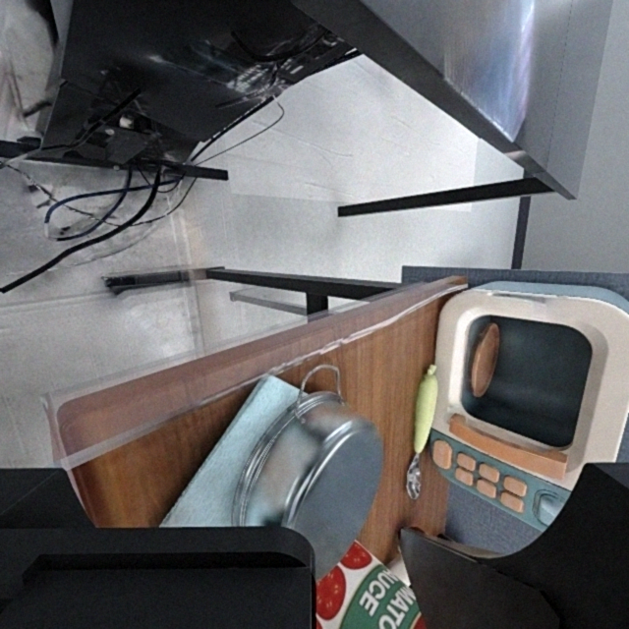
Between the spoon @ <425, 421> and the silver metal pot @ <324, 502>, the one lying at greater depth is the spoon.
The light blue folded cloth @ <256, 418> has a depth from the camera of 142 mm.
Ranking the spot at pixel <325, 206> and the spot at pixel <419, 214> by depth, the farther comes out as the spot at pixel <419, 214>.
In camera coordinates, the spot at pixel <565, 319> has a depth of 232 mm.
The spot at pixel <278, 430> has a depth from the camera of 144 mm.
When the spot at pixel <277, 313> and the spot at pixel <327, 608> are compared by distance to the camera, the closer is the spot at pixel <327, 608>.
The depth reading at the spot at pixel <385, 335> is 242 mm.
